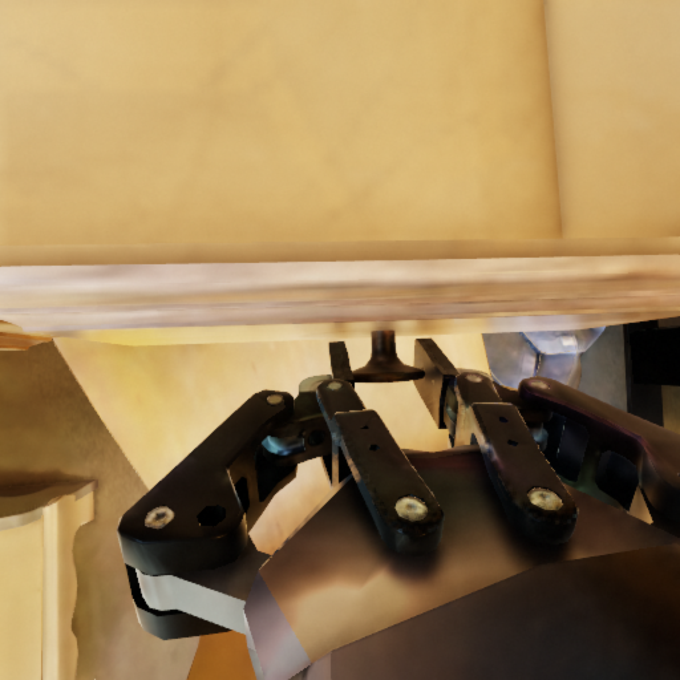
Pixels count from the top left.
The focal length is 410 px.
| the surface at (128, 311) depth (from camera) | 4.4in |
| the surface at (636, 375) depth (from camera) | 32.2in |
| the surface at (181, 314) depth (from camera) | 4.5in |
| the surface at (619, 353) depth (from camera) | 35.6in |
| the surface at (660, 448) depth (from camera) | 3.8in |
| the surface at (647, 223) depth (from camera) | 6.3in |
